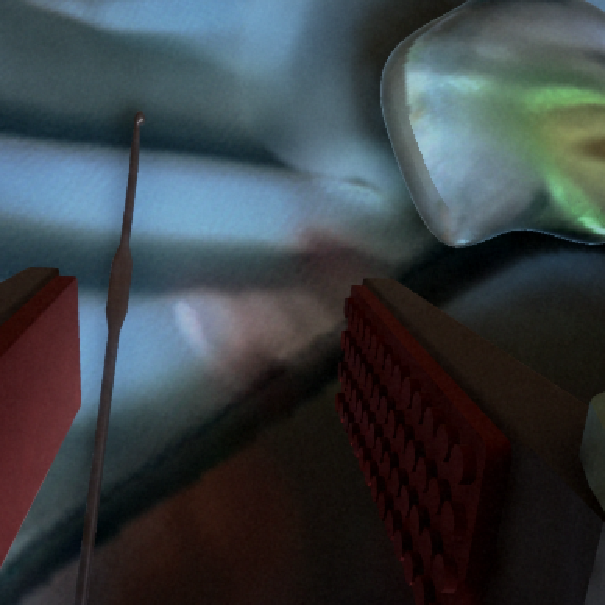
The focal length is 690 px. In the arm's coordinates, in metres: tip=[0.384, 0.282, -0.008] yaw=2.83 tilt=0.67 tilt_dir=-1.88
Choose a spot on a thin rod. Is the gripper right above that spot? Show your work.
Thin rod: at (114, 304)
Where the gripper would land: (208, 444)
Gap right in the image ~ -0.025 m
Gap up in the image ~ 0.035 m
Image right, in the arm's axes = (cos(yaw), sin(yaw)) = (cos(2.83), sin(2.83)) = (-0.952, 0.307)
Image up, in the arm's axes = (-sin(yaw), cos(yaw)) = (-0.307, -0.952)
Move = gap right * image right + gap up * image up = -0.025 * (-0.952, 0.307) + 0.035 * (-0.307, -0.952) = (0.013, -0.041) m
Target = tip + move = (0.384, 0.282) + (0.013, -0.041) = (0.397, 0.241) m
Length of the move = sqrt(0.013**2 + (-0.041)**2) = 0.043 m
Lined up (within 0.02 m)? 0.043 >= 0.02, so no
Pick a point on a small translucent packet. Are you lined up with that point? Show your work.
Small translucent packet: at (530, 109)
Where the gripper would land: (208, 444)
Gap right in the image ~ 0.080 m
Gap up in the image ~ 0.084 m
Image right, in the arm's axes = (cos(yaw), sin(yaw)) = (cos(2.83), sin(2.83)) = (-0.952, 0.307)
Image up, in the arm's axes = (-sin(yaw), cos(yaw)) = (-0.307, -0.952)
Move = gap right * image right + gap up * image up = 0.080 * (-0.952, 0.307) + 0.084 * (-0.307, -0.952) = (-0.102, -0.055) m
Target = tip + move = (0.384, 0.282) + (-0.102, -0.055) = (0.282, 0.227) m
Length of the move = sqrt((-0.102)**2 + (-0.055)**2) = 0.116 m
Lined up (within 0.02 m)? 0.116 >= 0.02, so no
